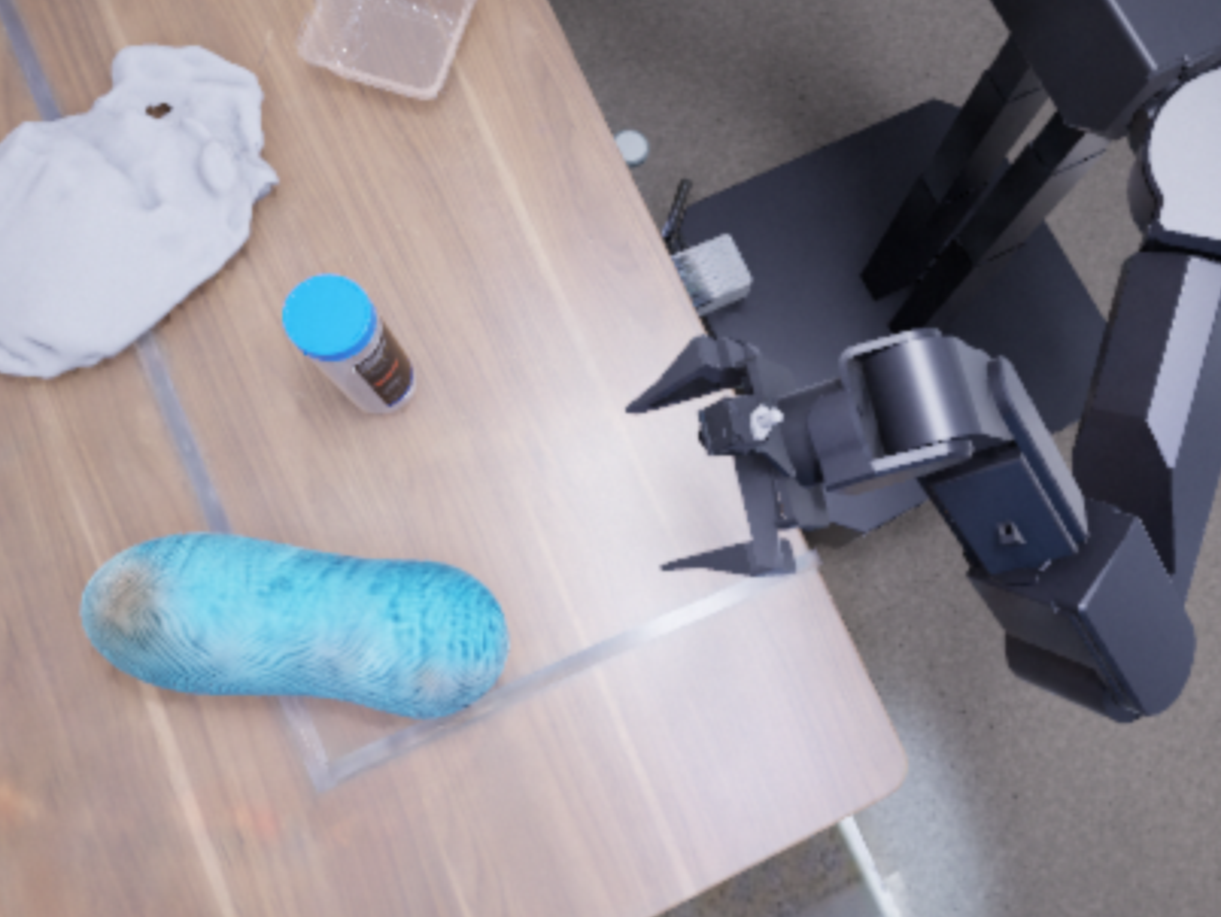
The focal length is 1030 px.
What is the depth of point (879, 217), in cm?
172.0
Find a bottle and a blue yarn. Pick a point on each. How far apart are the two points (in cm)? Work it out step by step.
Bottle: pixel (378, 374), depth ≈ 83.5 cm
Blue yarn: pixel (162, 617), depth ≈ 77.5 cm
Offset in the image plane ≈ 23.4 cm
Depth offset = 83.5 − 77.5 = 6.0 cm
Total distance = √(offset in the image plane² + depth offset²) = √(23.4² + 6.0²) = 24.2 cm
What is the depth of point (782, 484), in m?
0.58
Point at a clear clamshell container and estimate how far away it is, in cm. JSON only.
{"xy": [369, 34], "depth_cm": 101.1}
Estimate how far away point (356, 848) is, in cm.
85.3
